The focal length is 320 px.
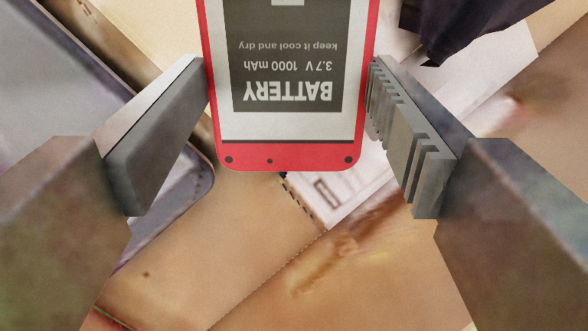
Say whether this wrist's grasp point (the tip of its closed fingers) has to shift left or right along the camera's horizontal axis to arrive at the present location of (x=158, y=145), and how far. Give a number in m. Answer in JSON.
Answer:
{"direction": "left", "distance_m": 0.023}

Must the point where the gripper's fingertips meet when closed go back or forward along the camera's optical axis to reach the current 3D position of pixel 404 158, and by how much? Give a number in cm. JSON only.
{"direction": "back", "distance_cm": 3.7}

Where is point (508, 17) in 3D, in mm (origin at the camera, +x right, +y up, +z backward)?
(74, 51, -110)

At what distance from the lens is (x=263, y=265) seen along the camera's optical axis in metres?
0.146

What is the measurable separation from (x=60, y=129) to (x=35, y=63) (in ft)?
0.062

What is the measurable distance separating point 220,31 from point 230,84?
1.4 cm

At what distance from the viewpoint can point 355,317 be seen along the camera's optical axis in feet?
0.399

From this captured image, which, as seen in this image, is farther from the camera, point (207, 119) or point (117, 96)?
point (207, 119)

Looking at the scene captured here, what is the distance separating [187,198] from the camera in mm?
118

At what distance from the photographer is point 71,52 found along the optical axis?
3.58 inches

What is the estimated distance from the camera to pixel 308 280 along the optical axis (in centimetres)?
13.9

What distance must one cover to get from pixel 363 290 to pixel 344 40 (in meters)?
0.093

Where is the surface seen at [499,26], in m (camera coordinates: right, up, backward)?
(0.072, 0.049, -0.112)

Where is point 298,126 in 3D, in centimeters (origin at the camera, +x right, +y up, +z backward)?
(0.1, 1.2, -9.6)

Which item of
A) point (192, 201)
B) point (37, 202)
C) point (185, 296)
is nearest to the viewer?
point (37, 202)

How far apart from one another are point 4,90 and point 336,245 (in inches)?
4.95

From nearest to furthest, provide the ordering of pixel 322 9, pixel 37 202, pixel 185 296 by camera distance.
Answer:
pixel 37 202
pixel 322 9
pixel 185 296

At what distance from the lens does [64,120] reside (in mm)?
97

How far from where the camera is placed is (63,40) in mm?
90

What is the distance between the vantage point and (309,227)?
0.477 ft

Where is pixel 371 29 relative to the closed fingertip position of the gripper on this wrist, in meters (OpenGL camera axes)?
(0.022, 0.009, 0.013)

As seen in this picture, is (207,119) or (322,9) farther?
(207,119)

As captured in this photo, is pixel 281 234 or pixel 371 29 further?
pixel 281 234

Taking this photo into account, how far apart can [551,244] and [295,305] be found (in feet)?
0.394

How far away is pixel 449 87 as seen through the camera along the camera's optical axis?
139mm

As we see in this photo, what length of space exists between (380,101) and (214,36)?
0.149 ft

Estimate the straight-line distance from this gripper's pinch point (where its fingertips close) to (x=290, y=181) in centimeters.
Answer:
5.1
